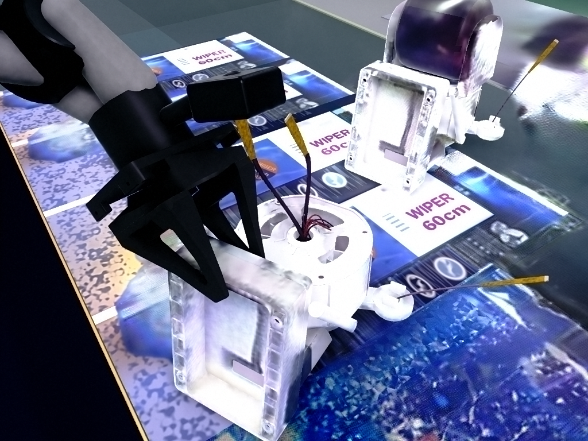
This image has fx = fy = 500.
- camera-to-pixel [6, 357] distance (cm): 133
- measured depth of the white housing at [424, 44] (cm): 60
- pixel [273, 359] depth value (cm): 35
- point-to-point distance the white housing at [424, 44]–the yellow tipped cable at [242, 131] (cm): 29
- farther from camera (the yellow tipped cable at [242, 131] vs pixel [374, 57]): pixel [374, 57]
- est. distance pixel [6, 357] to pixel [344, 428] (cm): 125
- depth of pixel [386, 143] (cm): 66
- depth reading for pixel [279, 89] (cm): 29
